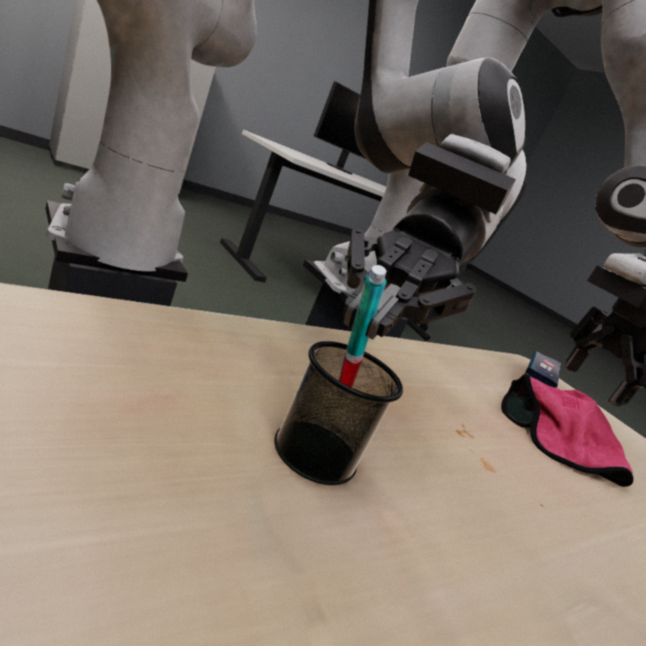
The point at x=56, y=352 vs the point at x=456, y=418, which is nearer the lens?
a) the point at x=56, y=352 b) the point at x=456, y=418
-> a
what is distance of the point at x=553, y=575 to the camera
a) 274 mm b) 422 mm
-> b
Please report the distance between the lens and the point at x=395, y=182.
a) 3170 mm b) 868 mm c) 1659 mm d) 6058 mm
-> b
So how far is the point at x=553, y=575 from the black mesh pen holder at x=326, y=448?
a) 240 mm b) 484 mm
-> a
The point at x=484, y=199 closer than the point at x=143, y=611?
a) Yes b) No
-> b
